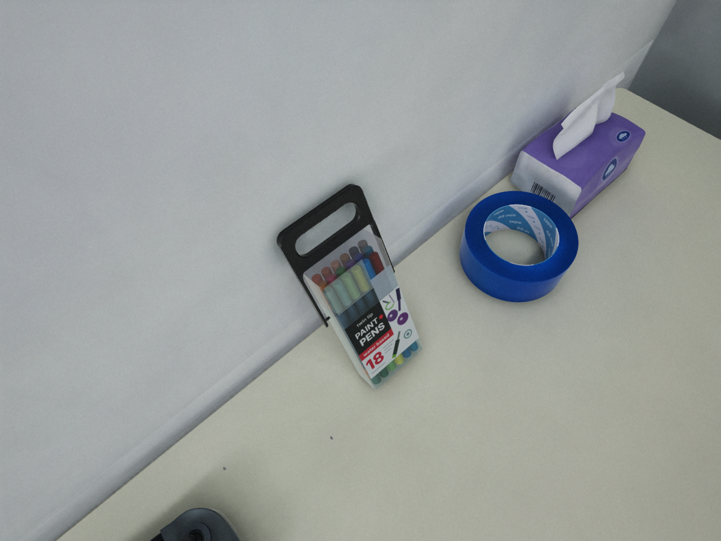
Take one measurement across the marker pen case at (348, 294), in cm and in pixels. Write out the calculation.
True size: about 7.7 cm
Edges: (316, 313), (394, 268)
Apparent size = sqrt((394 - 316)^2 + (313 - 268)^2) = 90 px
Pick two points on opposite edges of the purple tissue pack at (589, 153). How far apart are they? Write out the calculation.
True size: about 10.4 cm
Edges: (560, 120), (614, 180)
Apparent size = sqrt((614 - 560)^2 + (180 - 120)^2) = 81 px
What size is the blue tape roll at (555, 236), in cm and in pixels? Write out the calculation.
True size: about 11.6 cm
Edges: (463, 233), (573, 260)
Apparent size = sqrt((573 - 463)^2 + (260 - 233)^2) = 113 px
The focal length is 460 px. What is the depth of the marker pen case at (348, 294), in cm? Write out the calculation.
Distance = focal length * true size / apparent size = 460 * 7.7 / 90 = 39.4 cm
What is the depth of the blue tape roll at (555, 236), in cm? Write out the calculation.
Distance = focal length * true size / apparent size = 460 * 11.6 / 113 = 47.2 cm
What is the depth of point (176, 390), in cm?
40.0
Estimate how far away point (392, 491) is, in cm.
41.9
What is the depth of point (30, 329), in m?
0.252
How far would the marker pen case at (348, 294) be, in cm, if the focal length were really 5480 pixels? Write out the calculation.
Distance = focal length * true size / apparent size = 5480 * 7.7 / 90 = 468.8 cm
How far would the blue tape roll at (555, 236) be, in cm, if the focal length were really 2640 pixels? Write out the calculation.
Distance = focal length * true size / apparent size = 2640 * 11.6 / 113 = 271.0 cm
